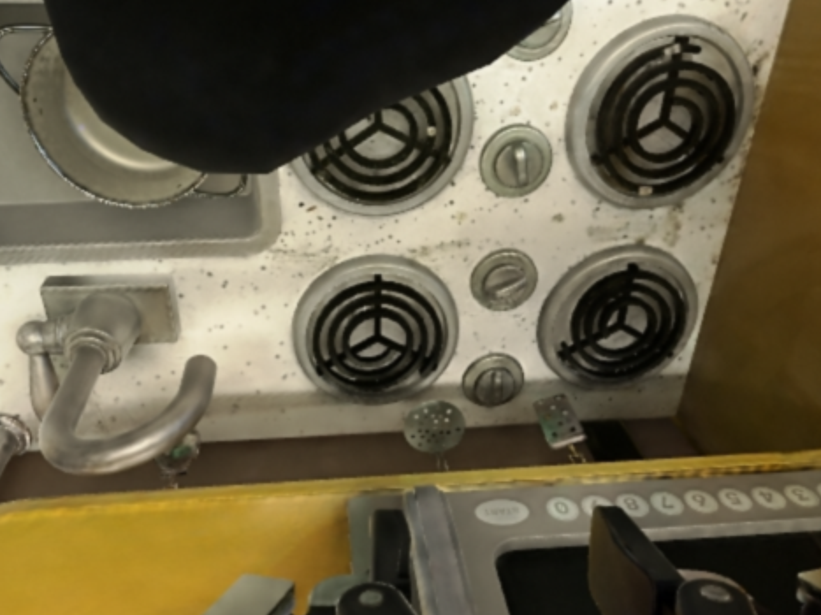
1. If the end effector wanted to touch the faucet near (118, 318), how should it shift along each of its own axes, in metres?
0.206 m to the left, 0.006 m up and 0.328 m forward.
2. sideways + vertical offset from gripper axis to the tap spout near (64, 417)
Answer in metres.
0.206 m to the left and 0.037 m down.
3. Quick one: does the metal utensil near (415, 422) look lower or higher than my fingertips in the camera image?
Higher.
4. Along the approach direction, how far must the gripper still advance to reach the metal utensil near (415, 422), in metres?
0.355 m.
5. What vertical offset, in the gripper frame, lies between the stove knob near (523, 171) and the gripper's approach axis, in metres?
0.107 m up.
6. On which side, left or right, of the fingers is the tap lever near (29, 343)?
Left.
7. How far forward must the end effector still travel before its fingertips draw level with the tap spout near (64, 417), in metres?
0.233 m.
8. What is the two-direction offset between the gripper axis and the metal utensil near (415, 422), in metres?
0.003 m to the right and 0.079 m down.
